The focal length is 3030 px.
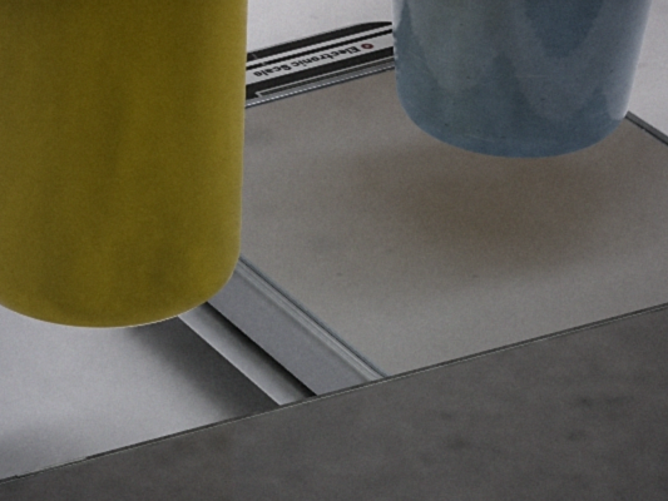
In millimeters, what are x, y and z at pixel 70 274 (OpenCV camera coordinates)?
(-56, 5, 649)

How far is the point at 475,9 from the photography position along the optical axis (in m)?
0.708

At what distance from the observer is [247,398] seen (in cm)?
74.7

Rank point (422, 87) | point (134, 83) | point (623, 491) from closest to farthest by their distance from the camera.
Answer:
1. point (623, 491)
2. point (134, 83)
3. point (422, 87)

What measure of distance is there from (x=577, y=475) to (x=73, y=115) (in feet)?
0.466

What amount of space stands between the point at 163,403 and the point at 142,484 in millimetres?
197

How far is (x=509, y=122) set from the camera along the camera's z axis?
0.724 meters

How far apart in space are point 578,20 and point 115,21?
13.6 centimetres

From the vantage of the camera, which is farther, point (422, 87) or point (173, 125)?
point (422, 87)

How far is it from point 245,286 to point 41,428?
6.0cm

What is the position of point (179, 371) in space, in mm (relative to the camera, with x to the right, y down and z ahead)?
(-39, 30, 756)

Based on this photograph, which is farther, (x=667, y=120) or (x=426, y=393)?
(x=667, y=120)

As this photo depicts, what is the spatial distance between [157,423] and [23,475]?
18.9 centimetres

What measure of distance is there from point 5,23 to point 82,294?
2.51 inches

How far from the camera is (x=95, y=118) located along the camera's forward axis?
63.0cm

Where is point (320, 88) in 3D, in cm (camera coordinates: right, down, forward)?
(-0.4, -4.4, 81.4)

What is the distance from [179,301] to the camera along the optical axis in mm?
659

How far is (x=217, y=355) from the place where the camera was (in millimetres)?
764

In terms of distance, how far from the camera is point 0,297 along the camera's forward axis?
660 mm

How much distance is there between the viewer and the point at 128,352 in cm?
76.3

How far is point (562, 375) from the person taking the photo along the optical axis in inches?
22.99

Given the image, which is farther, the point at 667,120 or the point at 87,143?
the point at 667,120

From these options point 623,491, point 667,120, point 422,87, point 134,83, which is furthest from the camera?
point 667,120
